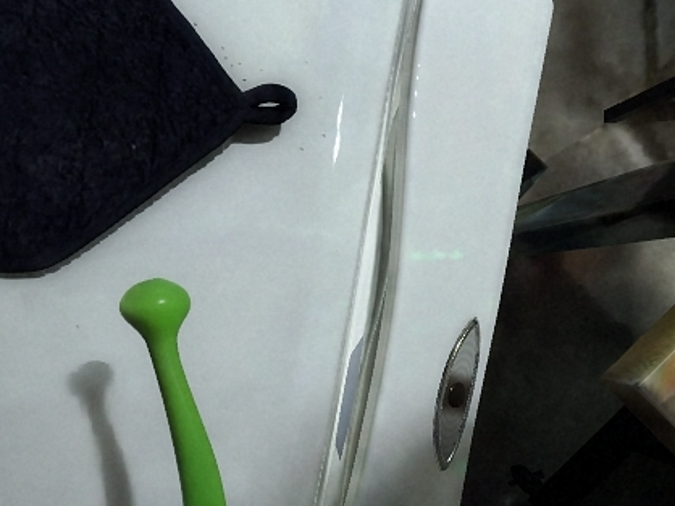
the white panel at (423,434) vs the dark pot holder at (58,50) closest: The dark pot holder
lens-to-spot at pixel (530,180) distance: 1150 millimeters
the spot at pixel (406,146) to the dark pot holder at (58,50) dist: 183 millimeters
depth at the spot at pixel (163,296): 93 millimeters
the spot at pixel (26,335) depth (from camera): 160 millimeters
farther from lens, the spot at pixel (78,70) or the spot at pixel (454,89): The spot at pixel (454,89)
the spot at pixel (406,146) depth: 242 millimeters
